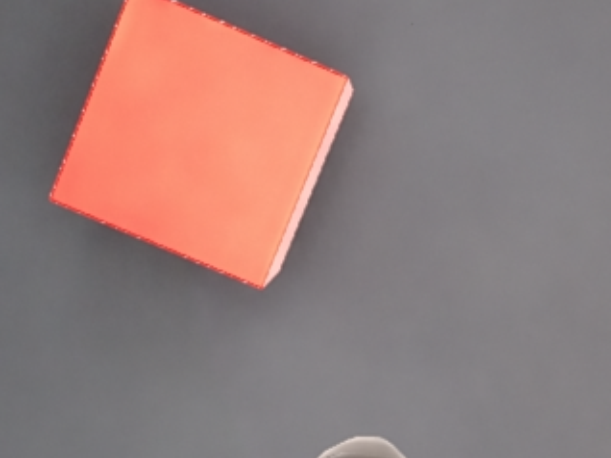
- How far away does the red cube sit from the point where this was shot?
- Depth: 185 mm.
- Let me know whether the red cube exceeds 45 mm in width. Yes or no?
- No.
